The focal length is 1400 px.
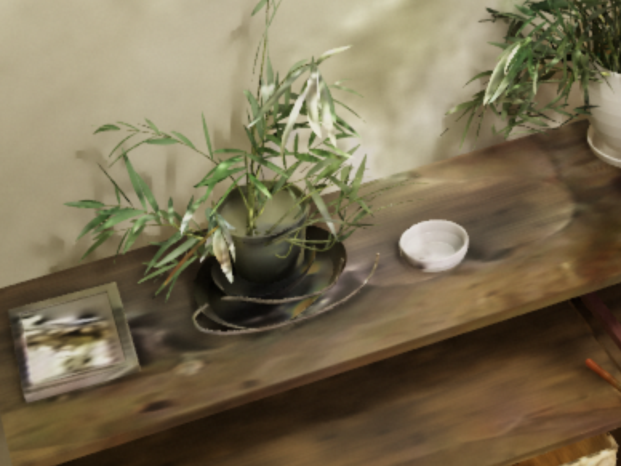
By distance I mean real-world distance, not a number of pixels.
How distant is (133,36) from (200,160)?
0.720ft

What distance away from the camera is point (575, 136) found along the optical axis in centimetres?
209.8

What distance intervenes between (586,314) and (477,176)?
0.36 metres

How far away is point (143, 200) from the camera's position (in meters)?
1.80

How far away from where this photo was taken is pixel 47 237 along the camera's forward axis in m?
1.98

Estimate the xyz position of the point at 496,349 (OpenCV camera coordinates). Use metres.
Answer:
(0.293, 0.184, 2.190)

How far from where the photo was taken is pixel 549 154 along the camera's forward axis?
2070 mm

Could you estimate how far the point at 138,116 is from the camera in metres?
1.92

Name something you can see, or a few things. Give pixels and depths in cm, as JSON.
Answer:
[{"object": "small white bowl", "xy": [421, 242], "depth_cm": 193.0}, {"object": "dark round dish", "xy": [324, 273], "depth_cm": 191.2}, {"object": "small potted plant", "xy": [252, 213], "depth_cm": 182.9}]

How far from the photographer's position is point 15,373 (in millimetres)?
1831

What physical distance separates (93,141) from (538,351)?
0.76 meters

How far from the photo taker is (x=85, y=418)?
1748 mm

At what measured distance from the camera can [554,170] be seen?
80.21 inches

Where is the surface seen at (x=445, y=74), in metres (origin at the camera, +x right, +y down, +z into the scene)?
(0.196, -0.230, 2.038)
